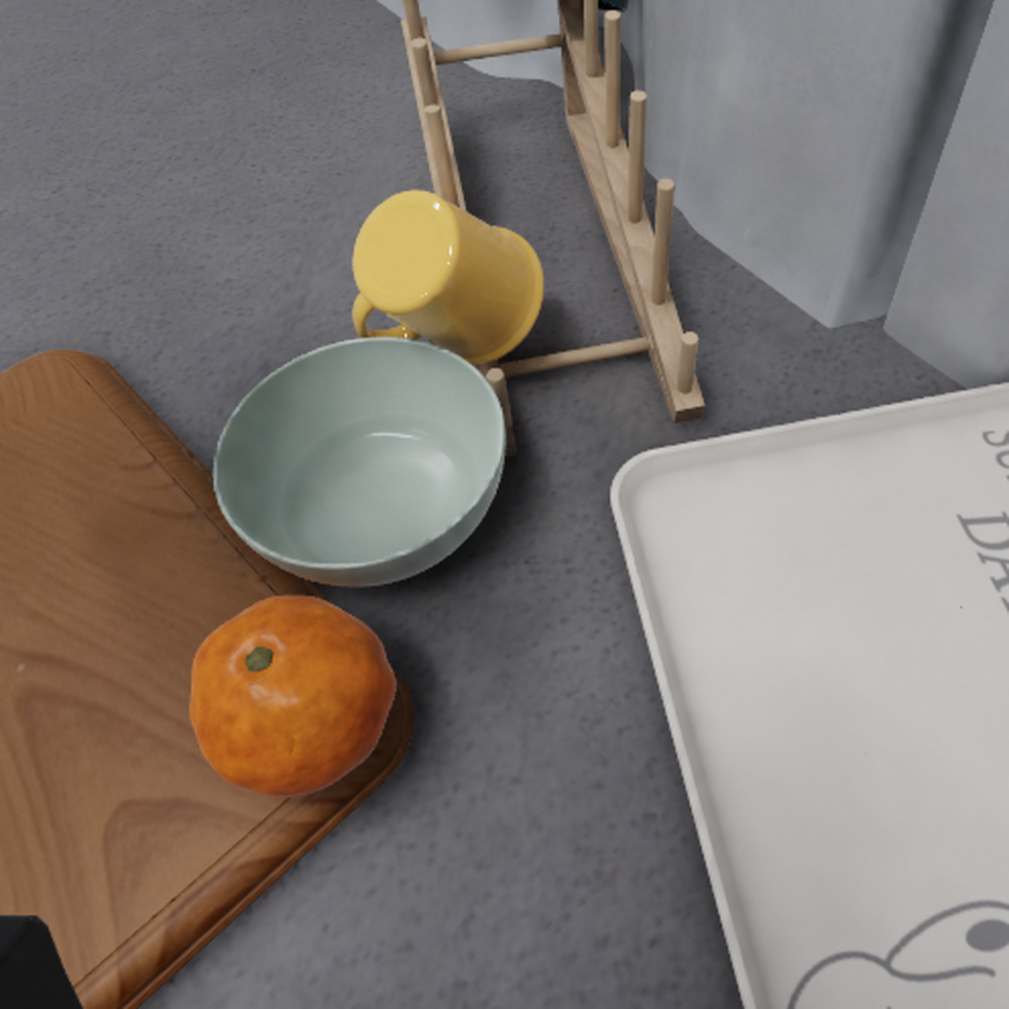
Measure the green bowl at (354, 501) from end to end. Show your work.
Physical size ≈ 13.9 cm
Endpoints: (213, 461), (504, 461)
Apparent size = 504 - 213 = 291 px
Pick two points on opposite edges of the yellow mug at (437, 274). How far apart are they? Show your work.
Physical size ≈ 9.9 cm
Endpoints: (354, 254), (543, 300)
Apparent size = sqrt((543 - 354)^2 + (300 - 254)^2) = 195 px
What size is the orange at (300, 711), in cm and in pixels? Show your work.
Physical size ≈ 7.1 cm
Endpoints: (237, 616), (343, 775)
Apparent size = sqrt((343 - 237)^2 + (775 - 616)^2) = 191 px
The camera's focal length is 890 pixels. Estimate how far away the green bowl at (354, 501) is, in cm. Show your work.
Distance from the camera = focal length * physical size / apparent size = 890 * 13.9 / 291 = 42.5 cm
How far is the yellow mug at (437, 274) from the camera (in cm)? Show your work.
Distance from the camera = focal length * physical size / apparent size = 890 * 9.9 / 195 = 45.2 cm
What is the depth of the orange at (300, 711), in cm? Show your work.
Distance from the camera = focal length * physical size / apparent size = 890 * 7.1 / 191 = 33.1 cm
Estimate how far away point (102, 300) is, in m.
0.566
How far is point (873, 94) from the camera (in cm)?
44.6
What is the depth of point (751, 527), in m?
0.449
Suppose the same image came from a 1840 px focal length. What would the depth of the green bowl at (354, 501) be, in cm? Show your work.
Distance from the camera = focal length * physical size / apparent size = 1840 * 13.9 / 291 = 87.9 cm
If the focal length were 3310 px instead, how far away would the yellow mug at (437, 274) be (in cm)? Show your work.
Distance from the camera = focal length * physical size / apparent size = 3310 * 9.9 / 195 = 168.0 cm
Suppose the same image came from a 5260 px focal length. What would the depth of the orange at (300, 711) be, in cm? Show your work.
Distance from the camera = focal length * physical size / apparent size = 5260 * 7.1 / 191 = 195.5 cm
